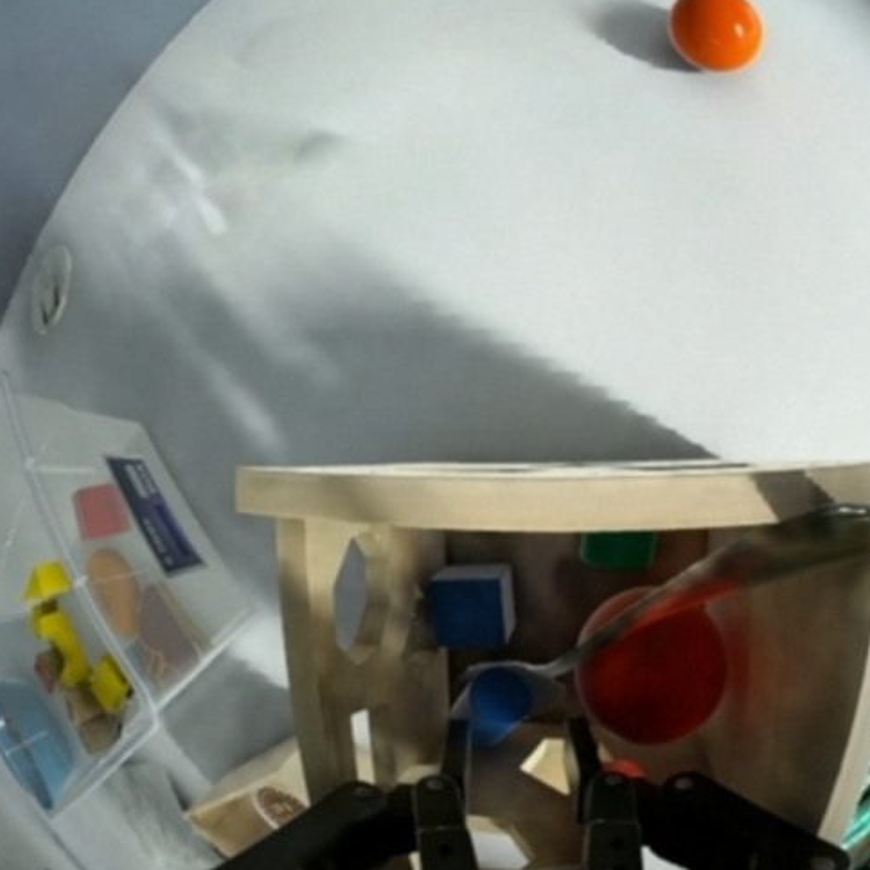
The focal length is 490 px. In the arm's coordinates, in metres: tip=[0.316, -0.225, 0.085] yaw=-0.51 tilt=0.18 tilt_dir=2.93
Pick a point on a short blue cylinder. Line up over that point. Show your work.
Short blue cylinder: at (500, 700)
Where the gripper would land: (528, 692)
Offset right in the image ≈ -0.010 m
Offset up in the image ≈ 0.000 m
Image right, in the arm's axes = (cos(yaw), sin(yaw)) = (cos(-0.51), sin(-0.51)) = (0.873, -0.488)
Image up, in the arm's axes = (-sin(yaw), cos(yaw)) = (0.488, 0.873)
Move = offset right × image right + offset up × image up = -0.010 × (0.873, -0.488) + 0.000 × (0.488, 0.873) = (-0.009, 0.005) m
Target = tip + move = (0.316, -0.225) + (-0.009, 0.005) = (0.307, -0.220) m
Length of the move = √((-0.009)² + 0.005²) = 0.010 m
Lined up already (within 0.02 m)? 0.010 < 0.02, so yes
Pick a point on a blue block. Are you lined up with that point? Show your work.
Blue block: at (462, 615)
Where the gripper would land: (528, 692)
Offset right in the image ≈ -0.028 m
Offset up in the image ≈ 0.034 m
Image right, in the arm's axes = (cos(yaw), sin(yaw)) = (cos(-0.51), sin(-0.51)) = (0.873, -0.488)
Image up, in the arm's axes = (-sin(yaw), cos(yaw)) = (0.488, 0.873)
Move = offset right × image right + offset up × image up = -0.028 × (0.873, -0.488) + 0.034 × (0.488, 0.873) = (-0.008, 0.043) m
Target = tip + move = (0.316, -0.225) + (-0.008, 0.043) = (0.308, -0.182) m
Length of the move = √((-0.008)² + 0.043²) = 0.044 m
Lined up (within 0.02 m)? 0.044 ≥ 0.02, so no
